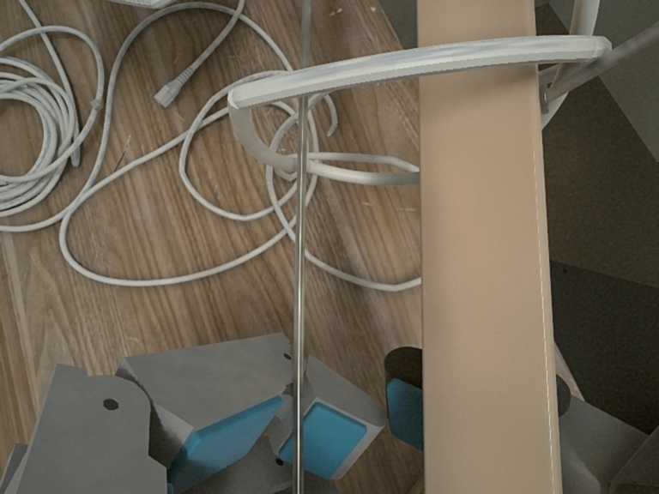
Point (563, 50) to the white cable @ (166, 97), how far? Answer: Around 350 mm.
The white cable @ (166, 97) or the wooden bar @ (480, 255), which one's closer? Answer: Should be the wooden bar.
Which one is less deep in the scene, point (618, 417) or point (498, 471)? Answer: Point (498, 471) is closest.
